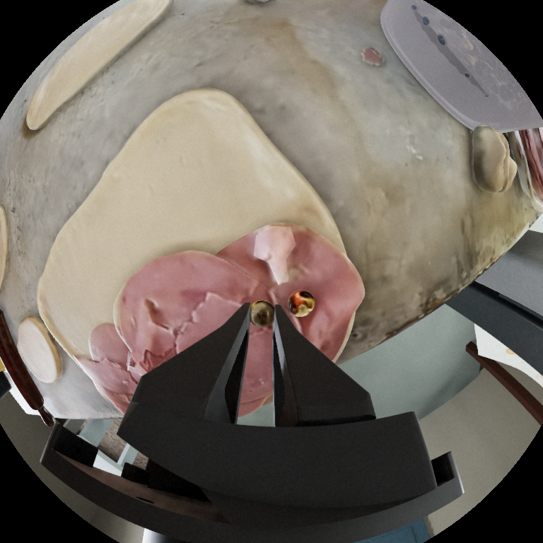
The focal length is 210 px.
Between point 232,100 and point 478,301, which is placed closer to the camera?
point 232,100

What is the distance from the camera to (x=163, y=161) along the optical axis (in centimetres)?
12.1

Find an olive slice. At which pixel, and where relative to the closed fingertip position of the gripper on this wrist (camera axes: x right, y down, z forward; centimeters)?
(260, 307), offset (-0.1, -0.3, -0.4)

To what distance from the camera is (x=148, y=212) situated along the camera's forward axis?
130 millimetres

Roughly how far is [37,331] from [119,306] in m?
0.20

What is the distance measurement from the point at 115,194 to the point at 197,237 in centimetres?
7.8

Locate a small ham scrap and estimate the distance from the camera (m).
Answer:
[372,57], 0.095 m

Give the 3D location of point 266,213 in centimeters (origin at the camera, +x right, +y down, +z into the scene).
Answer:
(-0.3, -3.6, 13.2)

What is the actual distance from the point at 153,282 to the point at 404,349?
165.4 centimetres

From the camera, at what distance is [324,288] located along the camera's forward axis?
0.465 feet

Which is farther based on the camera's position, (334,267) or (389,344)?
(389,344)

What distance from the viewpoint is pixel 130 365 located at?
0.531 ft

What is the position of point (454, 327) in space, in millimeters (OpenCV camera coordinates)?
(1486, 450, 1247)

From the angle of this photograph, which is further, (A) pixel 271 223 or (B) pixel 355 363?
(B) pixel 355 363

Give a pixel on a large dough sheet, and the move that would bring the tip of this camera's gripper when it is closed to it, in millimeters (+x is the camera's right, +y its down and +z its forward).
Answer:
(164, 195), offset (-68, -74, 11)

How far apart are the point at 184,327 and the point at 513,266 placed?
477 millimetres

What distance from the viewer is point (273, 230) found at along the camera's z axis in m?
0.13

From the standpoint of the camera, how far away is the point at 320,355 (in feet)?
0.20

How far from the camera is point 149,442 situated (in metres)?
0.03

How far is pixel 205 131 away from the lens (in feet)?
0.38
